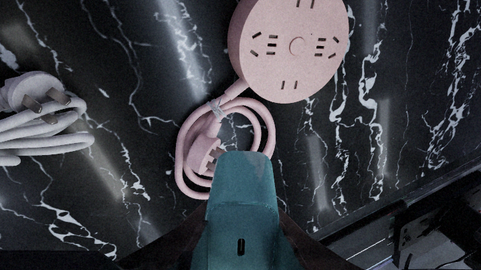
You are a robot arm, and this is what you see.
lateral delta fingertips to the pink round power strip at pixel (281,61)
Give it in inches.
1.1 in right
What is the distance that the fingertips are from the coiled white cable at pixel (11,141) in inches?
6.4 in
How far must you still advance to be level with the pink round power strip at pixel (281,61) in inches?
5.8 in
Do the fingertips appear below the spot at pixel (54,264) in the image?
no
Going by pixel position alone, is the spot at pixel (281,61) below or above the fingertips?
above
